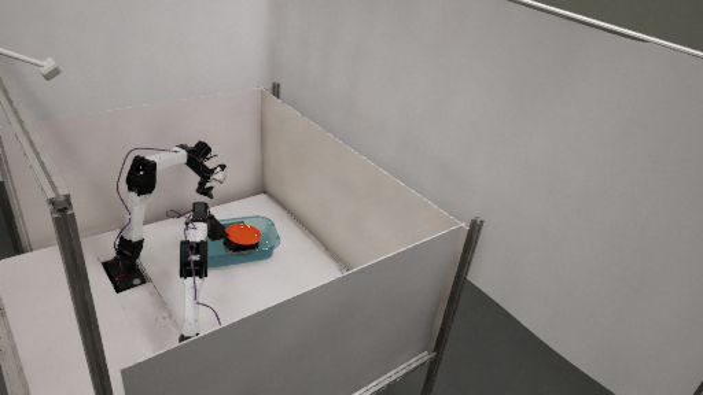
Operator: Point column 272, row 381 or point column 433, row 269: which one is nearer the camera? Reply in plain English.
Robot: Looking at point column 272, row 381 and point column 433, row 269, the camera sits closer to point column 272, row 381.
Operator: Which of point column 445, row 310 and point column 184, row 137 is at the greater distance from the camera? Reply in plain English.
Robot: Of point column 445, row 310 and point column 184, row 137, the one with the larger depth is point column 184, row 137.
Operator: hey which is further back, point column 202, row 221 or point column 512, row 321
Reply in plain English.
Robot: Between point column 512, row 321 and point column 202, row 221, the one that lies farther from the camera is point column 512, row 321.
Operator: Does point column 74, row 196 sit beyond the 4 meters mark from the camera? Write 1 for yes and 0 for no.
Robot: 0
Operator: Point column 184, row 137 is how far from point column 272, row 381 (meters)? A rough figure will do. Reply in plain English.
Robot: Point column 184, row 137 lies at a distance from point column 272, row 381 of about 1.3 meters.
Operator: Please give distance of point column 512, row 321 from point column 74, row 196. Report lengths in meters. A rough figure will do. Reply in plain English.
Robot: The vector from point column 512, row 321 to point column 74, row 196 has a length of 2.5 meters.
